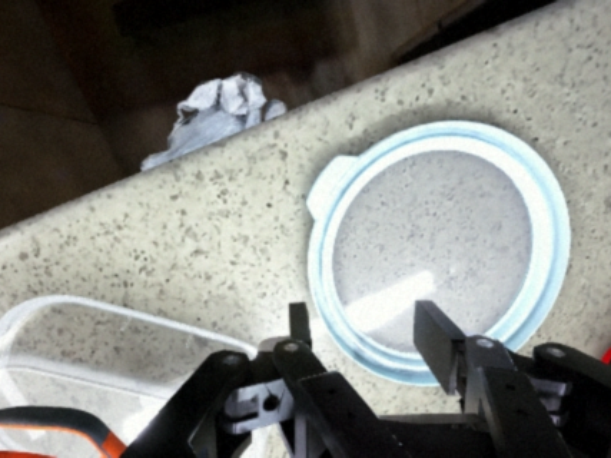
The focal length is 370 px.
Give the depth of the lid at (x=419, y=218) relative to the camera. [millimeters]
Answer:
261 millimetres
Is the brown panel at (x=472, y=6) nearer the camera than the surface at (x=431, y=344), or is it the reverse?
Answer:
the surface at (x=431, y=344)
The surface at (x=252, y=264) nearer to the lens than the surface at (x=66, y=7)? (yes/no)
Answer:
yes
